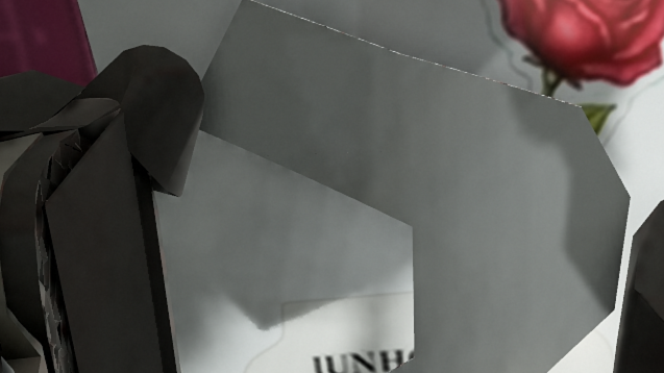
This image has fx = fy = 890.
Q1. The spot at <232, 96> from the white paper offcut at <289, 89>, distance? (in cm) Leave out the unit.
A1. 0.6

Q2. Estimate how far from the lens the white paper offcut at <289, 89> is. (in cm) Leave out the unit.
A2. 10.2

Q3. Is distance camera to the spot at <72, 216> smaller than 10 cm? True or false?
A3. True

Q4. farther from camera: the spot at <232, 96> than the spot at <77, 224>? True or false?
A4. True

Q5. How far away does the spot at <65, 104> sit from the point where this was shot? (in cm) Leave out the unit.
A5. 8.0

